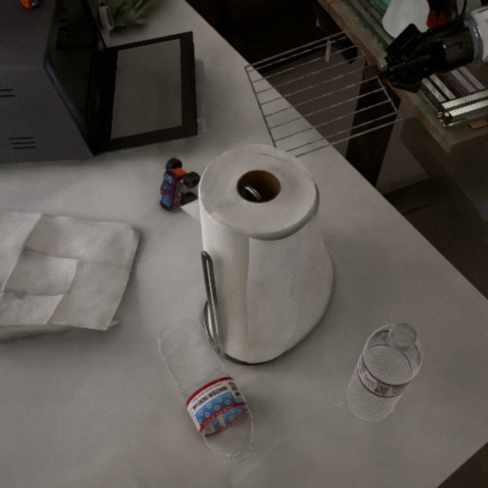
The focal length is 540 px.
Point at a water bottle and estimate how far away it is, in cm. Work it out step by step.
Position in the image: (382, 369)
Edges: (358, 360), (407, 388)
Span in the image = sqrt((407 - 358)^2 + (388 - 360)^2) = 56 px
True span ≈ 6.2 cm
Depth = focal length * true span / span in the image = 540 * 6.2 / 56 = 59.8 cm
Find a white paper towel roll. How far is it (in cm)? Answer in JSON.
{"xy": [260, 274], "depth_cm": 54.1}
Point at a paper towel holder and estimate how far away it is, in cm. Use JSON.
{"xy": [215, 345], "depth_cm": 71.1}
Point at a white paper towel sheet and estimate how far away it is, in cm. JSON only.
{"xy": [77, 258], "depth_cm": 77.3}
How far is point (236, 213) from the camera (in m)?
0.509
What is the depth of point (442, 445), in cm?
68.7
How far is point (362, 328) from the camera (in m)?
0.773
